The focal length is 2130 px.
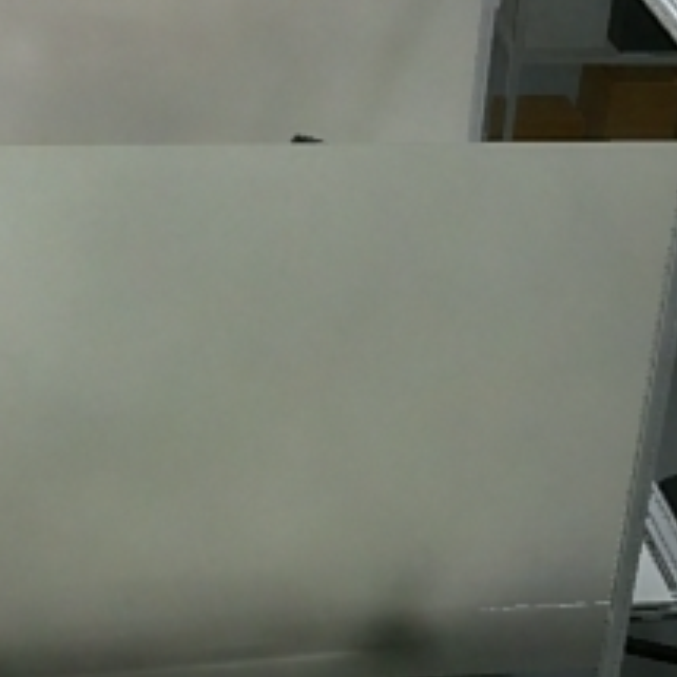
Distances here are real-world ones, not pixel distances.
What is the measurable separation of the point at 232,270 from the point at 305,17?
1303 millimetres

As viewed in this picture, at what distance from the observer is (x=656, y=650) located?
459.3 cm

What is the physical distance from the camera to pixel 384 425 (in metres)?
3.337

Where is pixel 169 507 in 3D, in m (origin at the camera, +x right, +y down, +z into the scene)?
(-0.265, 0.265, 3.341)

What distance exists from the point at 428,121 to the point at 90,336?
147.6 centimetres

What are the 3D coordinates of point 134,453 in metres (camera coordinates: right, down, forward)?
(-0.313, 0.177, 3.281)

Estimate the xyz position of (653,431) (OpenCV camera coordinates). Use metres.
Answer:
(0.505, 0.149, 3.410)

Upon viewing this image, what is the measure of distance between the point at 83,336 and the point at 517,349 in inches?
26.28

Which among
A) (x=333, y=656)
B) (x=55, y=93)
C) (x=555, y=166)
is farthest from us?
(x=55, y=93)

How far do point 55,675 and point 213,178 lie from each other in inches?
35.83

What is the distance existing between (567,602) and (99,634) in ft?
2.583

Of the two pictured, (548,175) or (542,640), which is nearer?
(548,175)

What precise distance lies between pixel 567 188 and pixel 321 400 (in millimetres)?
498

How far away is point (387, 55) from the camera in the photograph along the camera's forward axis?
438.6cm

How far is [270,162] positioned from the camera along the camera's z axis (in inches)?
121.36

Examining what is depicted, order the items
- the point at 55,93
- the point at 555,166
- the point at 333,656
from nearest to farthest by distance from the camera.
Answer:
the point at 555,166
the point at 333,656
the point at 55,93

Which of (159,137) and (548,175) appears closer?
(548,175)

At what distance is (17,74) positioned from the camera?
431.9 centimetres

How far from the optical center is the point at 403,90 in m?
4.425

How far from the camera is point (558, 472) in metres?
3.443

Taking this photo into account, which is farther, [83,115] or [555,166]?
[83,115]

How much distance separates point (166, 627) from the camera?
345.6 cm

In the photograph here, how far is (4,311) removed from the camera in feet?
10.246
